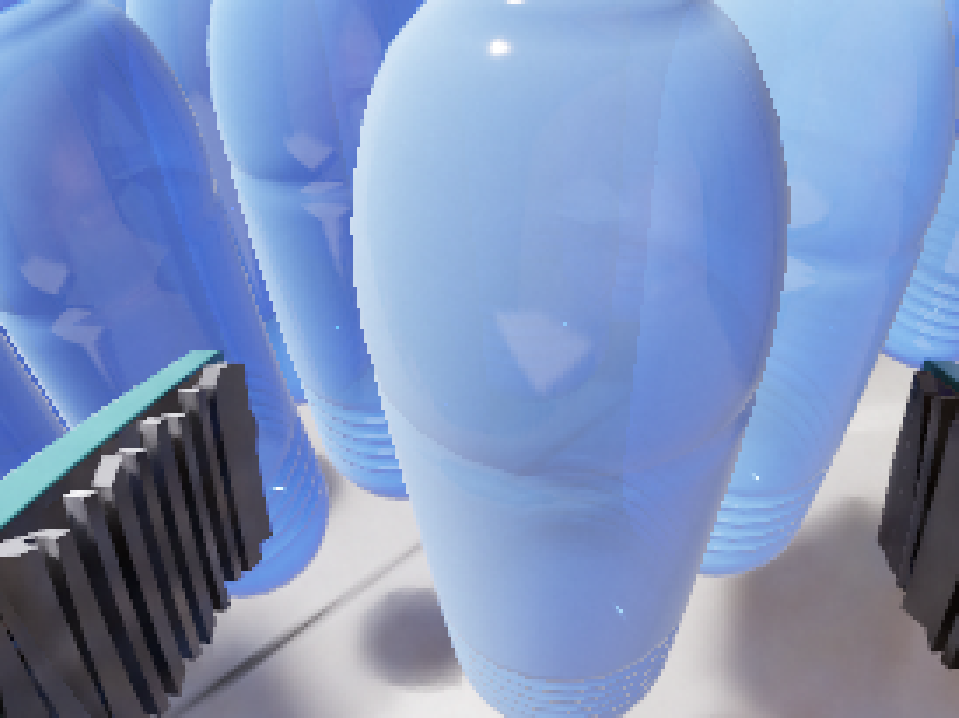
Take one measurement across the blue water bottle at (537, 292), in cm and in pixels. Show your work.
Real size ~ 4.9 cm
Edges: (357, 292), (780, 292)
Apparent size = 780 - 357 = 423 px
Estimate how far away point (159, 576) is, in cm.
5.7
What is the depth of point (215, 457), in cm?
6.8
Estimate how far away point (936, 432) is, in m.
0.065
